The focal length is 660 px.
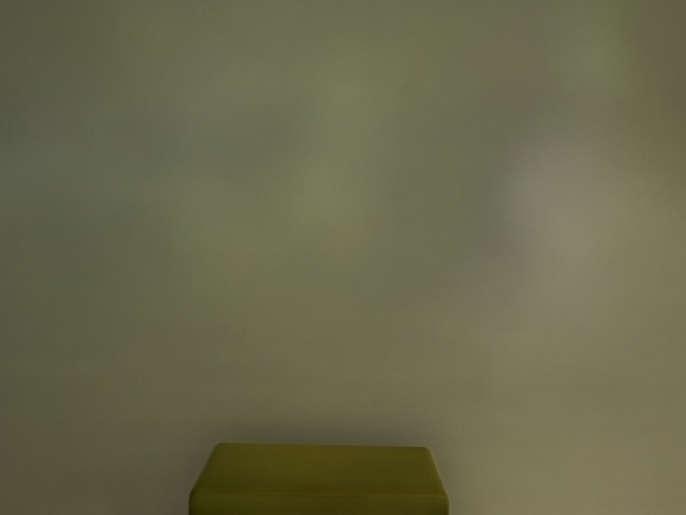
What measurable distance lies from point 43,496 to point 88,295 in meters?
0.032

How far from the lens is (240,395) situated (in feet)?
0.335

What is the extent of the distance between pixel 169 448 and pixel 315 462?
0.030 metres

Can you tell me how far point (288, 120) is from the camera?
3.88 inches

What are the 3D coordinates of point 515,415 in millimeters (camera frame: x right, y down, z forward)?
(27, 25, 103)

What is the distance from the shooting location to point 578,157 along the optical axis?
0.326 feet

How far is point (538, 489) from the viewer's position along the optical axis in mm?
104

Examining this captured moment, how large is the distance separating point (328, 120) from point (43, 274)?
4.8cm

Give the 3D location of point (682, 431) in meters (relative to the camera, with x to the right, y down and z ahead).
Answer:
(0.054, 0.028, 0.104)

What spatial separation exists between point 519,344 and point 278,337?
3.7cm

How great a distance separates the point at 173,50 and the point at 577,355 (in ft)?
0.251

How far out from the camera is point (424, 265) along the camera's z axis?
3.97 inches

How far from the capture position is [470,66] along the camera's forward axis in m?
0.098

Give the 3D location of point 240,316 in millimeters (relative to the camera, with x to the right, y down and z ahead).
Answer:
(-16, 9, 101)

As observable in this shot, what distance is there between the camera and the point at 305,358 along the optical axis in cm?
10.2

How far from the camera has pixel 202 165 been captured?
9.9cm

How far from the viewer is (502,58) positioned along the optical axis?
0.098 m

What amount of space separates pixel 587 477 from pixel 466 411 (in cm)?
2.2
